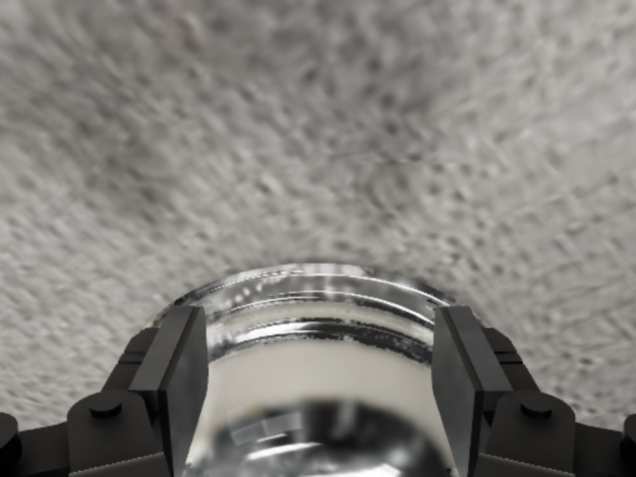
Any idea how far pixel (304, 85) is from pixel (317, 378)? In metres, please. 0.076
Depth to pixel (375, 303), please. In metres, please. 0.193
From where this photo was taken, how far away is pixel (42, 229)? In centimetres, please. 18.4
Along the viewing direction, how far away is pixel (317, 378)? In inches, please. 7.1
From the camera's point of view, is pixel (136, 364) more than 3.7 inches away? Yes.
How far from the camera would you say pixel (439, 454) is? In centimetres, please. 18.3
